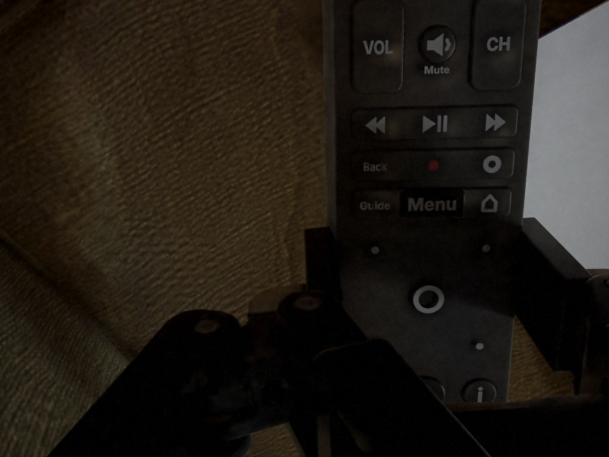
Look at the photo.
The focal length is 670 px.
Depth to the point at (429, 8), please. 13.9 cm.
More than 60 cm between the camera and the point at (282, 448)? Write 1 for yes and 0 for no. 0
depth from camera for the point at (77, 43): 23.6 cm.
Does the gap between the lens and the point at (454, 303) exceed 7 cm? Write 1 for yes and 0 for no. 1
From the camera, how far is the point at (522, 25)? 13.9 cm.
